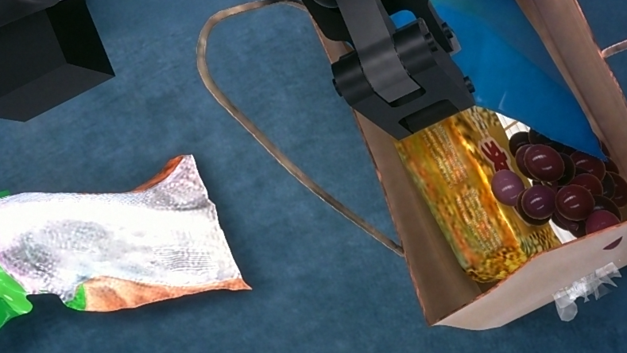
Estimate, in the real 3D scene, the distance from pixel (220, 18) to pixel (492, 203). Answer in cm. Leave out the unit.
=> 25.9
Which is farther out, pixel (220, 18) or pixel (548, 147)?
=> pixel (548, 147)
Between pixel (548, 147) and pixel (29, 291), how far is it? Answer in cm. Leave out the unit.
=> 32.4
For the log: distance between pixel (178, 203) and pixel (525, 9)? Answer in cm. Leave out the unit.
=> 23.7
